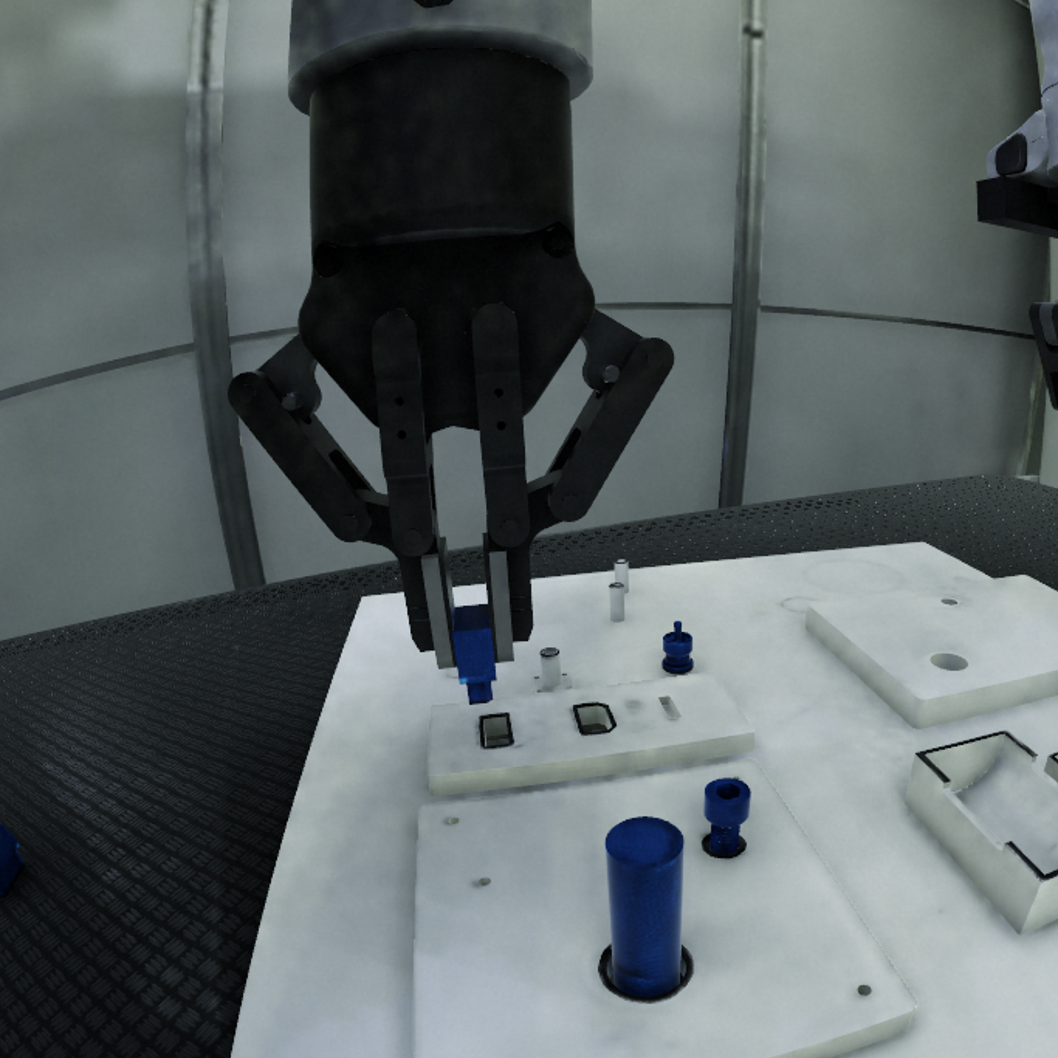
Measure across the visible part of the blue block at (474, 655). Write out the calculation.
Physical span ≈ 3.2 cm
Endpoints: (468, 605), (481, 702)
Span in pixels = √((481 − 468)² + (702 − 605)²) = 98 px
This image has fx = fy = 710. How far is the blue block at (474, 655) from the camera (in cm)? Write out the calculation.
Depth = focal length × physical span / span in pixels = 710 × 3.2 / 98 = 23.2 cm
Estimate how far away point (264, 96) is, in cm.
80.5
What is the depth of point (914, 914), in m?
0.170
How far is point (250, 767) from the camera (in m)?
0.253
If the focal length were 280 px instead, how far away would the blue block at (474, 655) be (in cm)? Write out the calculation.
Depth = focal length × physical span / span in pixels = 280 × 3.2 / 98 = 9.1 cm
